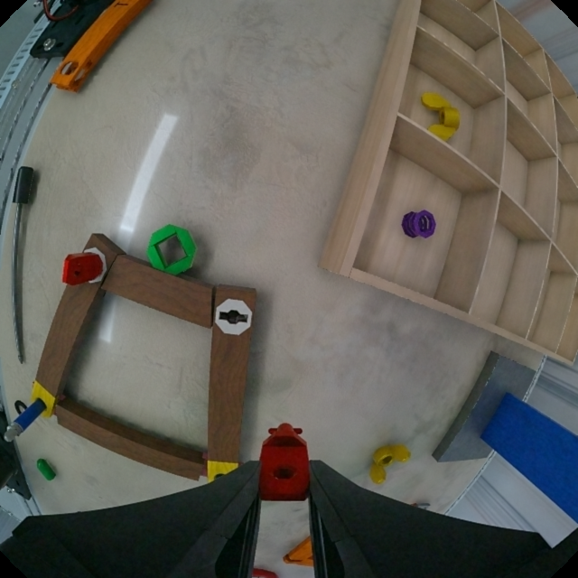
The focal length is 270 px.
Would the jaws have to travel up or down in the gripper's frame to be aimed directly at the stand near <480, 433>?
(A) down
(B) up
A

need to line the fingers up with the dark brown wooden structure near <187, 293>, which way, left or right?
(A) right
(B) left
B

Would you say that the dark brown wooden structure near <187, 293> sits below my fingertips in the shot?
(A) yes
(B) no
B

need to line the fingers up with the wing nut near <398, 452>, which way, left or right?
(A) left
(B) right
B

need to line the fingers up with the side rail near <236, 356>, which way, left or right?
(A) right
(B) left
B

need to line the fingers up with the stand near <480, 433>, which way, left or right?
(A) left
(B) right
B

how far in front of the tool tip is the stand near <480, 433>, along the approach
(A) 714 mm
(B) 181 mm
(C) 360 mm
B

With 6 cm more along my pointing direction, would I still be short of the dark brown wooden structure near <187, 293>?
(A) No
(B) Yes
B

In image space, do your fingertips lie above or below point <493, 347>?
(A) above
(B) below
B

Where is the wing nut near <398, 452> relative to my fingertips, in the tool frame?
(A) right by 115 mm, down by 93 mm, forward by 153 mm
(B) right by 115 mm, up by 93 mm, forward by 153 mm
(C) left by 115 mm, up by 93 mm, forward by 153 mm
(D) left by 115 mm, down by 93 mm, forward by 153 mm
A

